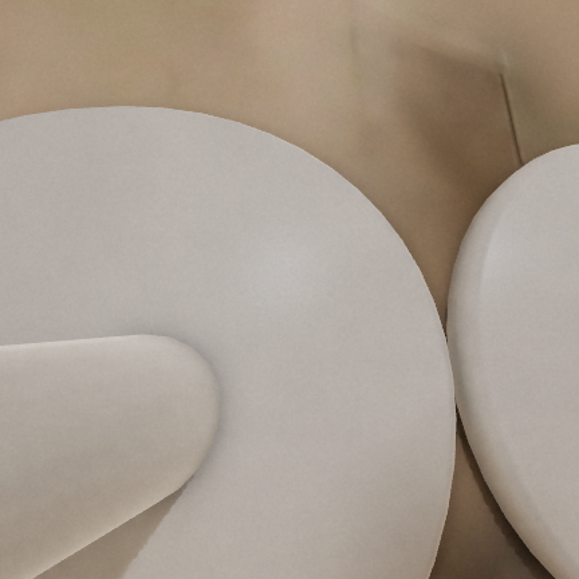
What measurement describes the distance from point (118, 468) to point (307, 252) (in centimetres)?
12.9

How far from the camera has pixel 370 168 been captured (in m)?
0.245

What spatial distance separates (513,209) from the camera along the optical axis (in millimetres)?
204

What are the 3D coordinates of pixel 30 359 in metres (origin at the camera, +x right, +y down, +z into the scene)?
(-0.053, 0.014, 0.090)

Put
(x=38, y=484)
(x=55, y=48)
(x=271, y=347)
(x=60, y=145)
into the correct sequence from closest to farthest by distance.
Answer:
1. (x=38, y=484)
2. (x=271, y=347)
3. (x=60, y=145)
4. (x=55, y=48)

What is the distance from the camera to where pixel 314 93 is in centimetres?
26.0

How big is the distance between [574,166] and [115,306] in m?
0.321

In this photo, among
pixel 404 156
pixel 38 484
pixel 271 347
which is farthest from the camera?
pixel 404 156

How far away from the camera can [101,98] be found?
0.848 ft

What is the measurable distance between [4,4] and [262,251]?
10.79 inches

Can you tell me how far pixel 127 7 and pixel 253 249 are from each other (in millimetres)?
240

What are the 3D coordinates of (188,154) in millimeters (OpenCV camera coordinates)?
(-54, -84, 212)

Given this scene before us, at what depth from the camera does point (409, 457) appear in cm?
17.4

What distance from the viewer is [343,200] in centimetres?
20.7

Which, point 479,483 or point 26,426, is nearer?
point 26,426

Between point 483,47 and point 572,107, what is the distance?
0.353ft

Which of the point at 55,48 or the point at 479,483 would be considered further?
the point at 55,48

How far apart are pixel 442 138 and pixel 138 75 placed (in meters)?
0.239

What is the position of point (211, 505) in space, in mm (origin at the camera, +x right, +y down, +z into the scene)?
(-28, 91, 165)

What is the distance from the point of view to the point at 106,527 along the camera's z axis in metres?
0.109

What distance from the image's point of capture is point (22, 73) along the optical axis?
263 mm

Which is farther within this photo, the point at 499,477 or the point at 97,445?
the point at 499,477

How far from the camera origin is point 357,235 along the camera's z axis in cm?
20.1
